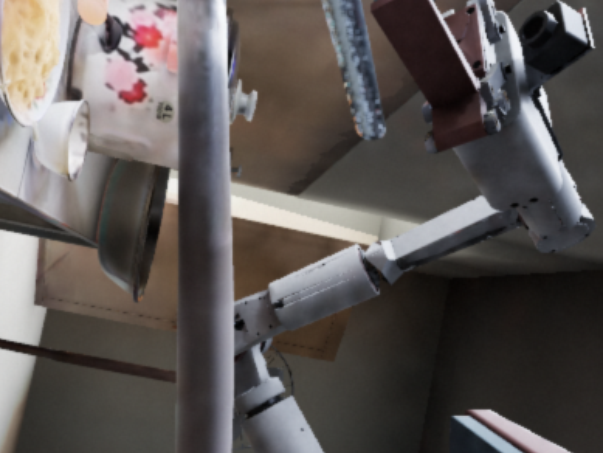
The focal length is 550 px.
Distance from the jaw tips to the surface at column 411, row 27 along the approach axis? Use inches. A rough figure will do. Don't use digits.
Five inches

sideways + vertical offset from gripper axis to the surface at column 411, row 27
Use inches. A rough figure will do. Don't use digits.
Three inches right / five inches up

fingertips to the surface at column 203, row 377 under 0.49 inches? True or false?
False

